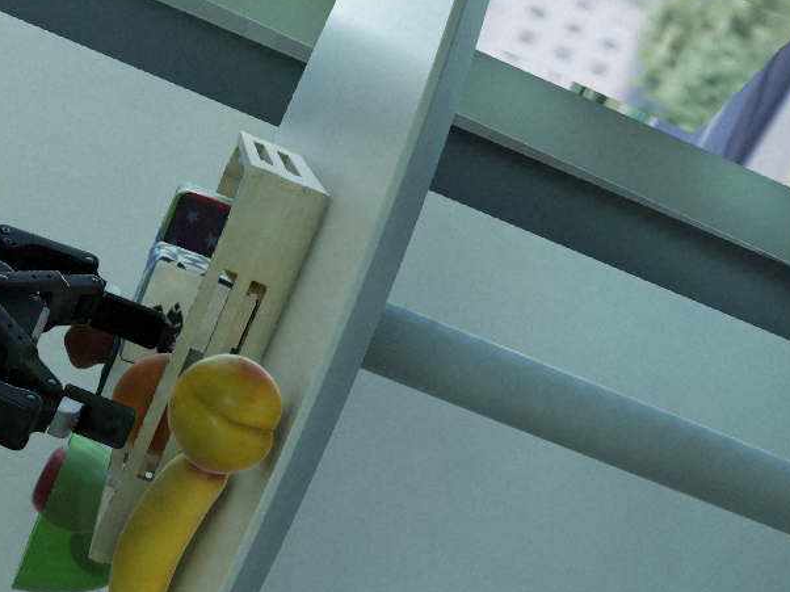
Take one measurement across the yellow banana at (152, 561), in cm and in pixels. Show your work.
Physical span ~ 4.0 cm
Edges: (118, 543), (173, 573)
Apparent span = sqrt((173 - 118)**2 + (573 - 543)**2) = 63 px
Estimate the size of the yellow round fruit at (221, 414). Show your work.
Physical span ~ 6.1 cm
Edges: (204, 469), (241, 355)
Apparent span = sqrt((241 - 204)**2 + (469 - 355)**2) = 120 px
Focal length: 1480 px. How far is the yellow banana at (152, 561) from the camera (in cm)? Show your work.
Distance from the camera = focal length * physical span / apparent span = 1480 * 4.0 / 63 = 94.0 cm
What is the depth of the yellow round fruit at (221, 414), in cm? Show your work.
Distance from the camera = focal length * physical span / apparent span = 1480 * 6.1 / 120 = 75.2 cm
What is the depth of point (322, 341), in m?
0.75
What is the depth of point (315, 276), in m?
0.87
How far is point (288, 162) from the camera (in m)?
1.16
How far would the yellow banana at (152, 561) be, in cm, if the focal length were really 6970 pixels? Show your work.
Distance from the camera = focal length * physical span / apparent span = 6970 * 4.0 / 63 = 442.5 cm
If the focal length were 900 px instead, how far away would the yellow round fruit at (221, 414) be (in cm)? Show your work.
Distance from the camera = focal length * physical span / apparent span = 900 * 6.1 / 120 = 45.8 cm
